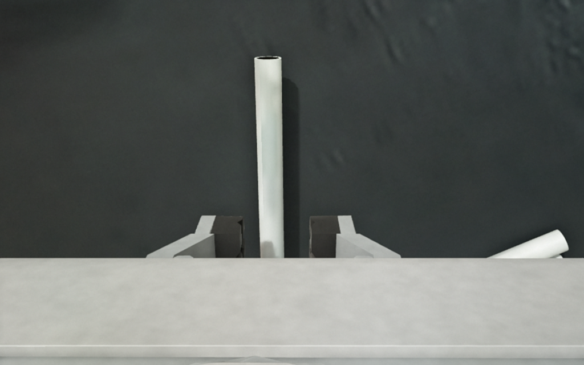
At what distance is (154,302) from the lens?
4.81 inches

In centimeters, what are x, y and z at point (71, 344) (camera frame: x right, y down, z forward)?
(-4.4, 3.2, 10.9)

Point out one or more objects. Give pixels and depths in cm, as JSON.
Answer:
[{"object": "pole", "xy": [271, 197], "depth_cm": 20.9}]

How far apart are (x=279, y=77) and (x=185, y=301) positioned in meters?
0.099

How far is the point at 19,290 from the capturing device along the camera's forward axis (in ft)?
0.414

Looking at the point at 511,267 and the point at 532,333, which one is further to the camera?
the point at 511,267

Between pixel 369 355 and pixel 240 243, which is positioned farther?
pixel 240 243

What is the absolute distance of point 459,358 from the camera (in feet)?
0.357

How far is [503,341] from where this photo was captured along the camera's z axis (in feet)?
0.360

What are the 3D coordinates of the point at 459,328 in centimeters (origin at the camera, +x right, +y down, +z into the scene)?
(3.5, 3.0, 11.4)

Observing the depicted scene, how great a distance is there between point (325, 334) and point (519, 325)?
41mm

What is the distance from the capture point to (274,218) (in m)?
0.213

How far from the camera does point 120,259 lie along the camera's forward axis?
0.464ft

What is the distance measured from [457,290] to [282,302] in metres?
0.041

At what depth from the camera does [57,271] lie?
0.134 m

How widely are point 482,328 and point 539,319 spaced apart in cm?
1.4

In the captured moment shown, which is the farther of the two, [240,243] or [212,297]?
[240,243]

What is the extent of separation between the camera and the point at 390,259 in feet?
0.466
